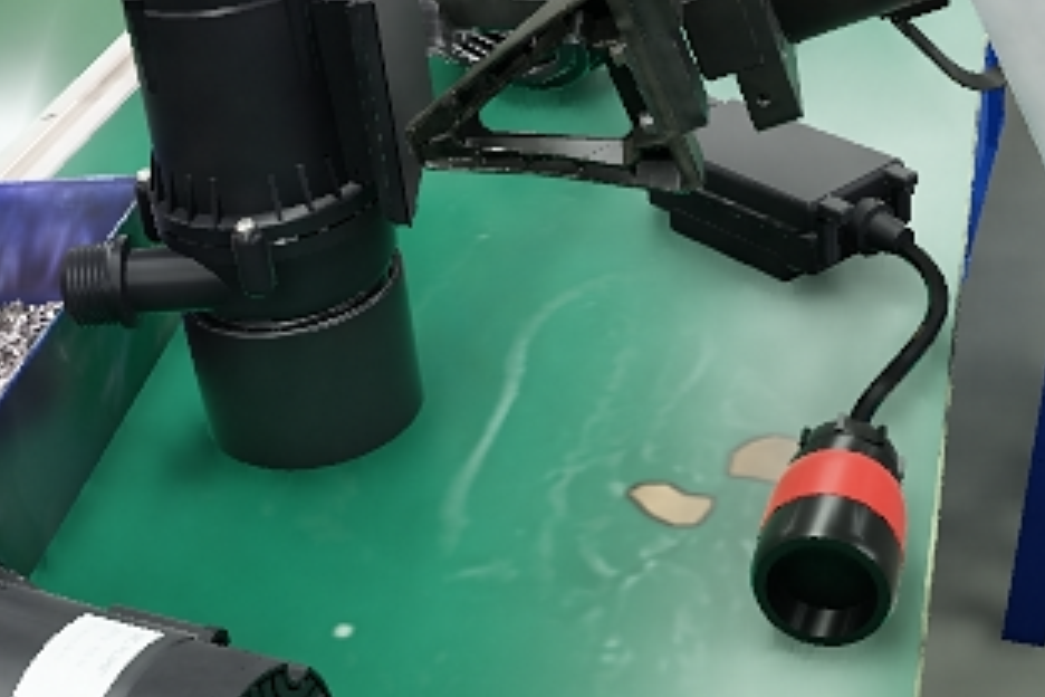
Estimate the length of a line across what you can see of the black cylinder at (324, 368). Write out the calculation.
Physical size ≈ 7.2 cm
Endpoints: (204, 406), (414, 340)
Size in pixels = √((414 − 204)² + (406 − 340)²) = 220 px
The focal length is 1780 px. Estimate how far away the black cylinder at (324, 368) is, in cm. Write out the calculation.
Depth = focal length × physical size / size in pixels = 1780 × 7.2 / 220 = 58.3 cm
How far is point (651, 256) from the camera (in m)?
0.65
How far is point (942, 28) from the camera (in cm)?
77.8
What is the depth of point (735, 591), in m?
0.49
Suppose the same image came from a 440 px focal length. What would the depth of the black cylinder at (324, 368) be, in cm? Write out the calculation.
Depth = focal length × physical size / size in pixels = 440 × 7.2 / 220 = 14.4 cm
